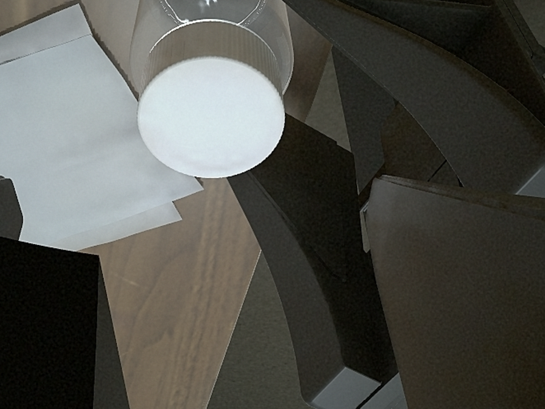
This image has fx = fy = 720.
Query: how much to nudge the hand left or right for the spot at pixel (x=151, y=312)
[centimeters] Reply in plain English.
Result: The left/right displacement of the spot at pixel (x=151, y=312) relative to the tool tip is 3.2 cm to the left.
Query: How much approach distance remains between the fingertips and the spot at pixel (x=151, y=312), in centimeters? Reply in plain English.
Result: Depth-wise, along the approach, the spot at pixel (x=151, y=312) lies in front of the fingers by 11.5 cm.
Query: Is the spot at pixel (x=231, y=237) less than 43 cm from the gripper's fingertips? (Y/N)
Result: Y
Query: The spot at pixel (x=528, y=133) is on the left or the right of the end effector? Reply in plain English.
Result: Relative to the gripper, the spot at pixel (x=528, y=133) is on the right.
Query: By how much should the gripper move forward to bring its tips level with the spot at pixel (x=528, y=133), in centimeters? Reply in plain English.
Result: The approach-axis offset between the TCP and the spot at pixel (x=528, y=133) is 1.7 cm.
